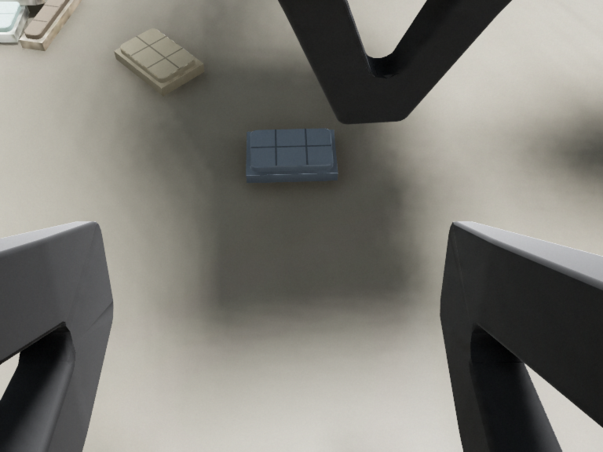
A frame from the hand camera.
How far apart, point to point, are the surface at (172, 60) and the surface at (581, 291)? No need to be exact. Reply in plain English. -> I'd say 16 centimetres.
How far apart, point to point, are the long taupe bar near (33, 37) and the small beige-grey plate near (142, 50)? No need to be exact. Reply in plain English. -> I'd say 4 centimetres.
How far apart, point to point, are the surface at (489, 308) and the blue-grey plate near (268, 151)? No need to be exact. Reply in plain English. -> I'd say 11 centimetres.
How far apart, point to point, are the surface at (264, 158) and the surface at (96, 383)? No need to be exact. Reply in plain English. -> I'd say 10 centimetres.
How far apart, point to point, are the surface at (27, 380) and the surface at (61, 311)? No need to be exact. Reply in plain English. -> I'd say 1 centimetre.
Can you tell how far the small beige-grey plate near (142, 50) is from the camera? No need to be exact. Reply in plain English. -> Roughly 19 centimetres.
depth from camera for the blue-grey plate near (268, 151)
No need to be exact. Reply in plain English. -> 17 centimetres from the camera.
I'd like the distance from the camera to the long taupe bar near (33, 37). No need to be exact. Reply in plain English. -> It's about 20 centimetres away.
